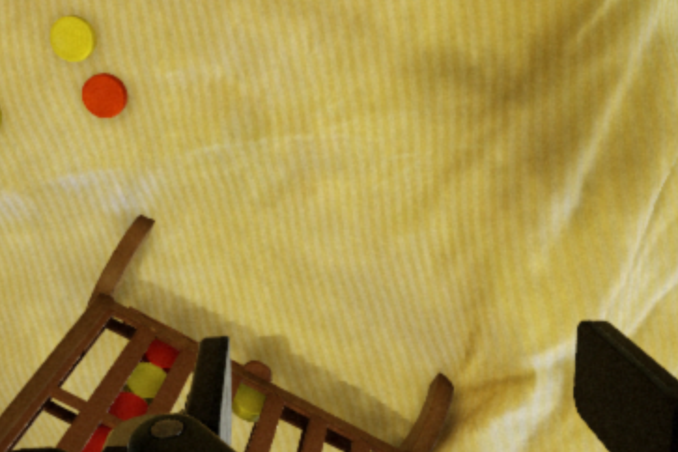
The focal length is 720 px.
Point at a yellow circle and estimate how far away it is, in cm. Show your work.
Position in the image: (70, 45)
Edge pixels: (73, 14), (73, 61)
Size in pixels = 61 − 14 = 47 px
Physical size ≈ 3.2 cm
Depth = focal length × physical size ÷ size in pixels = 720 × 3.2 ÷ 47 = 49.0 cm
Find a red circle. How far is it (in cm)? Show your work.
Position in the image: (105, 94)
Edge pixels: (88, 78), (121, 111)
Size in pixels = √((121 − 88)² + (111 − 78)²) = 47 px
Physical size ≈ 3.2 cm
Depth = focal length × physical size ÷ size in pixels = 720 × 3.2 ÷ 47 = 49.0 cm
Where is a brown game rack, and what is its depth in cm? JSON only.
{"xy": [49, 380], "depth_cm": 44.2}
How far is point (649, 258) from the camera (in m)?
0.466
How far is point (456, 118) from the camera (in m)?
0.462
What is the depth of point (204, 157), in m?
0.514
